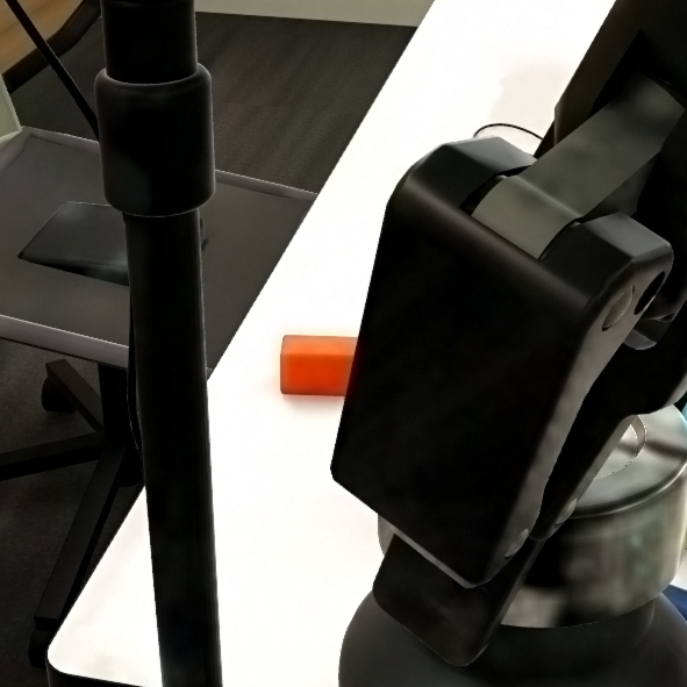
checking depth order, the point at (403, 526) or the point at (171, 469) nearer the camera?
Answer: the point at (403, 526)
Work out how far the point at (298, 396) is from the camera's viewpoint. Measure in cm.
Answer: 84.5 cm
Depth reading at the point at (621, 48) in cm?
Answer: 16.4 cm
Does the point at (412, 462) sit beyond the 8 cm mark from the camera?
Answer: yes
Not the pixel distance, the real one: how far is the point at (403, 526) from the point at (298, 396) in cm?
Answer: 66.2 cm
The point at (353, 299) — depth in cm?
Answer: 96.0 cm
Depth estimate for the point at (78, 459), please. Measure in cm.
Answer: 189.3 cm
